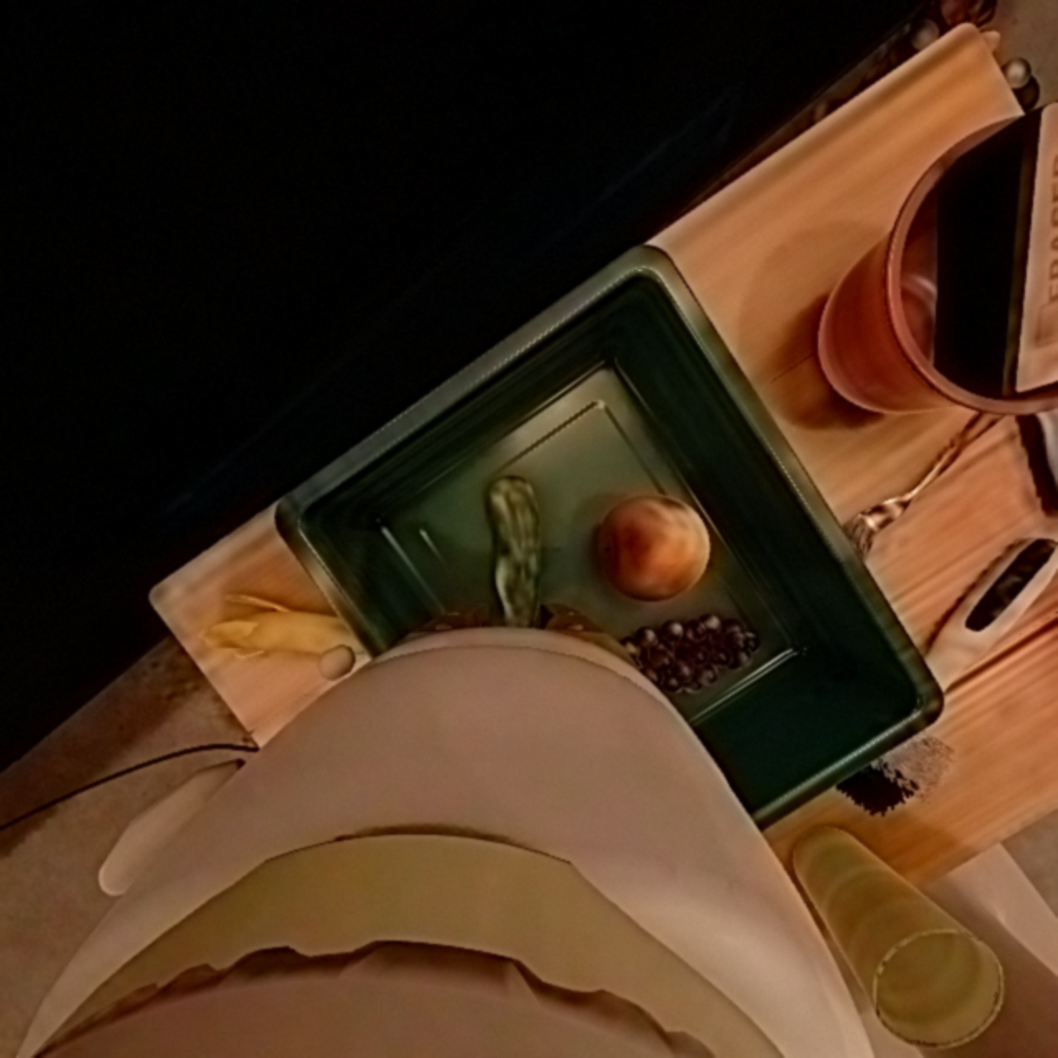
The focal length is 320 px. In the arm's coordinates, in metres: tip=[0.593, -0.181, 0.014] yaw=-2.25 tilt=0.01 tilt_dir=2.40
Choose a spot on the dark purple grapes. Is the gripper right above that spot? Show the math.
Dark purple grapes: pixel (729, 645)
Spot straight below the gripper: (518, 605)
Gap right in the picture ≈ 0.159 m
Gap up in the picture ≈ -0.033 m
Picture right, in the arm's axes = (cos(yaw), sin(yaw)) = (cos(-2.25), sin(-2.25)) = (-0.628, -0.778)
Picture up, in the arm's axes = (-sin(yaw), cos(yaw)) = (0.778, -0.628)
Move = gap right * picture right + gap up * picture up = 0.159 * (-0.628, -0.778) + (-0.033) * (0.778, -0.628) = (-0.126, -0.103) m
Target = tip + move = (0.593, -0.181) + (-0.126, -0.103) = (0.467, -0.284) m
Distance to move = sqrt((-0.126)^2 + (-0.103)^2) = 0.163 m
Lined up (within 0.02 m)? 0.163 >= 0.02, so no
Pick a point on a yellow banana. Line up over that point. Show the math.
Yellow banana: pixel (300, 638)
Spot straight below the gripper: (518, 605)
Gap right in the picture ≈ -0.165 m
Gap up in the picture ≈ -0.028 m
Picture right, in the arm's axes = (cos(yaw), sin(yaw)) = (cos(-2.25), sin(-2.25)) = (-0.628, -0.778)
Picture up, in the arm's axes = (-sin(yaw), cos(yaw)) = (0.778, -0.628)
Move = gap right * picture right + gap up * picture up = -0.165 * (-0.628, -0.778) + (-0.028) * (0.778, -0.628) = (0.082, 0.146) m
Target = tip + move = (0.593, -0.181) + (0.082, 0.146) = (0.675, -0.035) m
Distance to move = sqrt(0.082^2 + 0.146^2) = 0.167 m
Lined up already (within 0.02 m)? 0.167 >= 0.02, so no
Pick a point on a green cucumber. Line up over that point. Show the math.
Green cucumber: pixel (509, 564)
Spot straight below the gripper: (518, 605)
Gap right in the picture ≈ -0.005 m
Gap up in the picture ≈ 0.030 m
Picture right, in the arm's axes = (cos(yaw), sin(yaw)) = (cos(-2.25), sin(-2.25)) = (-0.628, -0.778)
Picture up, in the arm's axes = (-sin(yaw), cos(yaw)) = (0.778, -0.628)
Move = gap right * picture right + gap up * picture up = -0.005 * (-0.628, -0.778) + 0.030 * (0.778, -0.628) = (0.026, -0.015) m
Target = tip + move = (0.593, -0.181) + (0.026, -0.015) = (0.619, -0.196) m
Distance to move = sqrt(0.026^2 + (-0.015)^2) = 0.030 m
Lined up already (within 0.02 m)? 0.030 >= 0.02, so no
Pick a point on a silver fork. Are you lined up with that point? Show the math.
Silver fork: pixel (870, 521)
Spot straight below the gripper: (518, 605)
Gap right in the picture ≈ 0.288 m
Gap up in the picture ≈ 0.059 m
Picture right, in the arm's axes = (cos(yaw), sin(yaw)) = (cos(-2.25), sin(-2.25)) = (-0.628, -0.778)
Picture up, in the arm's axes = (-sin(yaw), cos(yaw)) = (0.778, -0.628)
Move = gap right * picture right + gap up * picture up = 0.288 * (-0.628, -0.778) + 0.059 * (0.778, -0.628) = (-0.135, -0.261) m
Target = tip + move = (0.593, -0.181) + (-0.135, -0.261) = (0.458, -0.442) m
Distance to move = sqrt((-0.135)^2 + (-0.261)^2) = 0.294 m
Lined up (within 0.02 m)? 0.294 >= 0.02, so no
